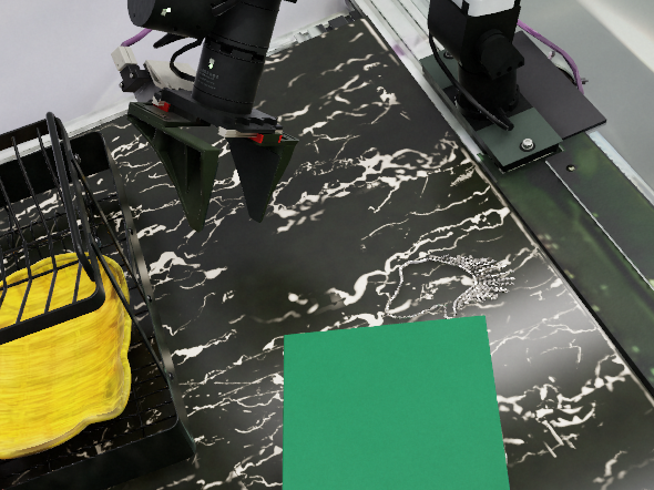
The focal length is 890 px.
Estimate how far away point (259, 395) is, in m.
0.85
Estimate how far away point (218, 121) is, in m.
0.78
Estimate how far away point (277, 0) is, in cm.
76.5
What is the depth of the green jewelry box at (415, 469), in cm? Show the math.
Physical span ≈ 17.2 cm
Edge pixels: (282, 476), (506, 465)
Apparent span = √((506 − 282)² + (476 − 465)²) = 224 px
Depth = focal length × physical span / apparent span = 890 × 17.2 / 224 = 68.3 cm
